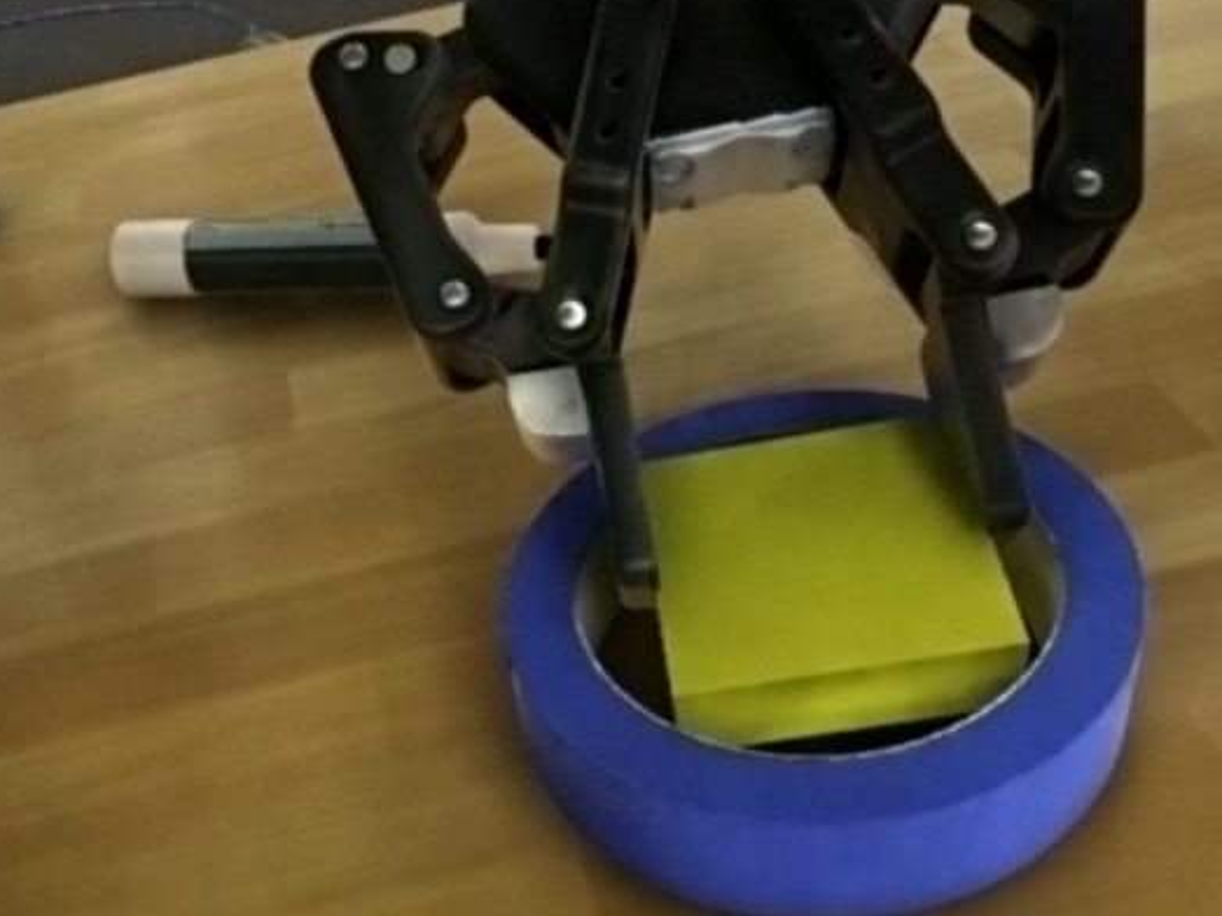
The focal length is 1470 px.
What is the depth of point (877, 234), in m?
0.250
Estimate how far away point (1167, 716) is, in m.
0.234
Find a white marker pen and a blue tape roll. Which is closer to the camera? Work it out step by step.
White marker pen: pixel (178, 244), depth ≈ 36.9 cm
Blue tape roll: pixel (800, 826), depth ≈ 20.1 cm
Depths: 20.1 < 36.9
Answer: blue tape roll
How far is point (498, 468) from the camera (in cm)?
30.9
